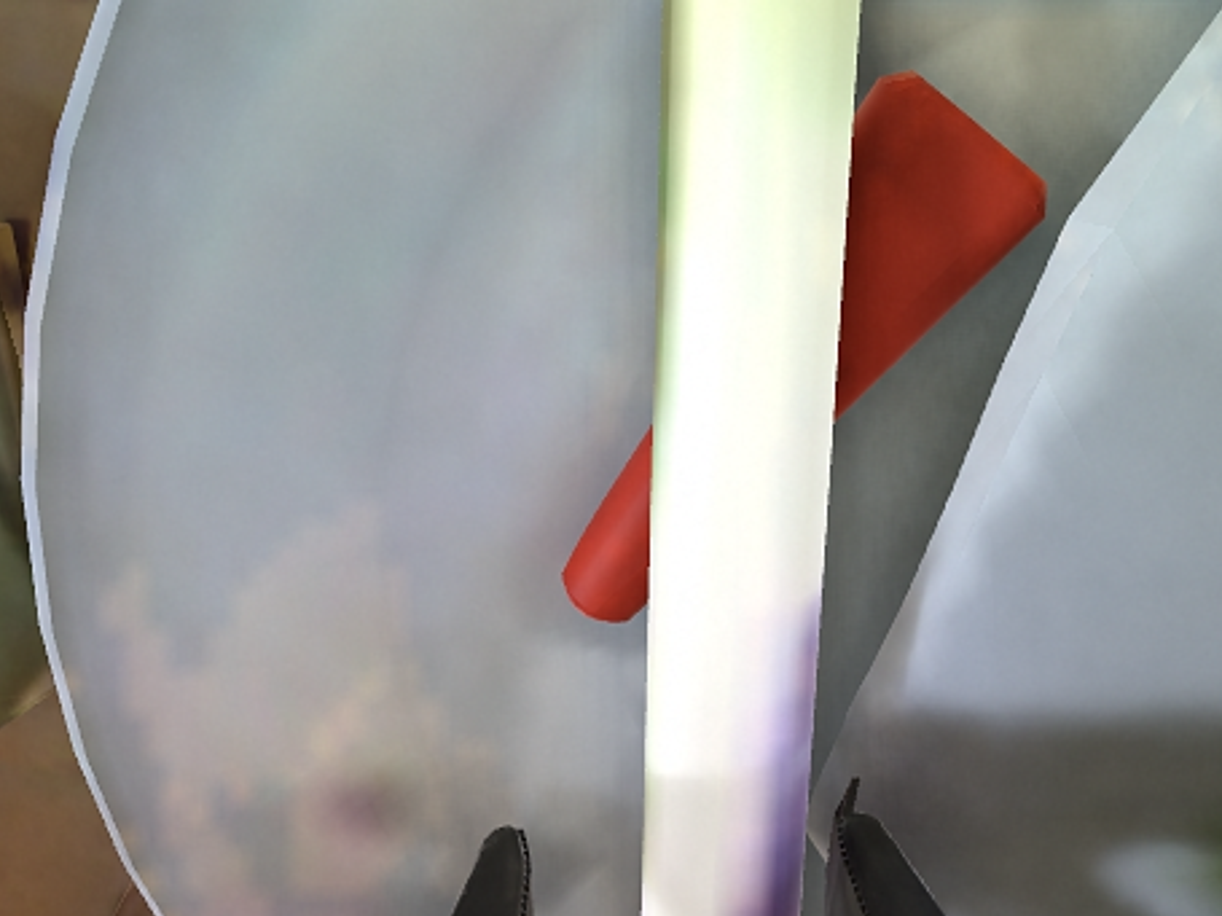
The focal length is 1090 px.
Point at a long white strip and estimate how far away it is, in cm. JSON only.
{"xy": [737, 552], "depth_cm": 9.2}
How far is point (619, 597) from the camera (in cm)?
10.8
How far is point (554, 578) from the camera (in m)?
0.111
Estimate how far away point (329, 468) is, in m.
0.095
